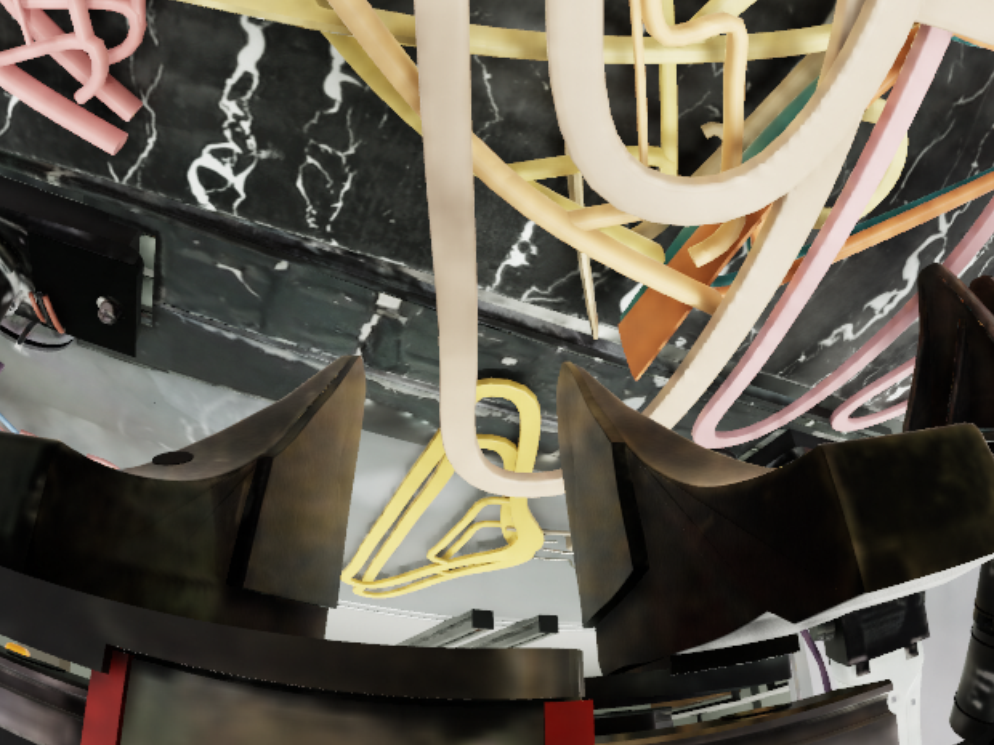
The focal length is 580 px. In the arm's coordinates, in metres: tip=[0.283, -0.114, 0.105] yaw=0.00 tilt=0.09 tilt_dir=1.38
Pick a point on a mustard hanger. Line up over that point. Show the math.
Mustard hanger: at (533, 535)
Where the gripper would land: (466, 286)
Error right in the image ≈ 0.042 m
Error up in the image ≈ -0.343 m
Image right, in the arm's axes = (cos(yaw), sin(yaw)) = (cos(0.00), sin(0.00)) = (1.000, 0.000)
Image up, in the arm's axes = (-sin(yaw), cos(yaw)) = (0.000, 1.000)
Move = error right · image right + error up · image up = 0.042 · (1.000, 0.000) + (-0.343) · (0.000, 1.000) = (0.042, -0.343) m
New position = tip + move = (0.283, -0.114) + (0.042, -0.343) = (0.325, -0.457) m
Distance to move = √(0.042² + (-0.343)²) = 0.346 m
Already lined up (within 0.02 m)? 0.346 ≥ 0.02, so no
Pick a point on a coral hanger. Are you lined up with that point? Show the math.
Coral hanger: at (39, 100)
Where the gripper would land: (466, 286)
Error right in the image ≈ -0.162 m
Error up in the image ≈ 0.051 m
Image right, in the arm's axes = (cos(yaw), sin(yaw)) = (cos(0.00), sin(0.00)) = (1.000, 0.000)
Image up, in the arm's axes = (-sin(yaw), cos(yaw)) = (0.000, 1.000)
Move = error right · image right + error up · image up = -0.162 · (1.000, 0.000) + 0.051 · (0.000, 1.000) = (-0.162, 0.051) m
New position = tip + move = (0.283, -0.114) + (-0.162, 0.051) = (0.121, -0.063) m
Distance to move = √((-0.162)² + 0.051²) = 0.170 m
Lined up (within 0.02 m)? 0.170 ≥ 0.02, so no
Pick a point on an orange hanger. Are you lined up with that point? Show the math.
Orange hanger: at (654, 313)
Where the gripper would land: (466, 286)
Error right in the image ≈ 0.073 m
Error up in the image ≈ -0.052 m
Image right, in the arm's axes = (cos(yaw), sin(yaw)) = (cos(0.00), sin(0.00)) = (1.000, 0.000)
Image up, in the arm's axes = (-sin(yaw), cos(yaw)) = (0.000, 1.000)
Move = error right · image right + error up · image up = 0.073 · (1.000, 0.000) + (-0.052) · (0.000, 1.000) = (0.073, -0.052) m
New position = tip + move = (0.283, -0.114) + (0.073, -0.052) = (0.356, -0.166) m
Distance to move = √(0.073² + (-0.052)²) = 0.090 m
Lined up (within 0.02 m)? 0.090 ≥ 0.02, so no
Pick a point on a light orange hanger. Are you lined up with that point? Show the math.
Light orange hanger: at (735, 74)
Where the gripper would land: (466, 286)
Error right in the image ≈ 0.073 m
Error up in the image ≈ 0.056 m
Image right, in the arm's axes = (cos(yaw), sin(yaw)) = (cos(0.00), sin(0.00)) = (1.000, 0.000)
Image up, in the arm's axes = (-sin(yaw), cos(yaw)) = (0.000, 1.000)
Move = error right · image right + error up · image up = 0.073 · (1.000, 0.000) + 0.056 · (0.000, 1.000) = (0.073, 0.056) m
New position = tip + move = (0.283, -0.114) + (0.073, 0.056) = (0.356, -0.058) m
Distance to move = √(0.073² + 0.056²) = 0.092 m
Lined up (within 0.02 m)? 0.092 ≥ 0.02, so no
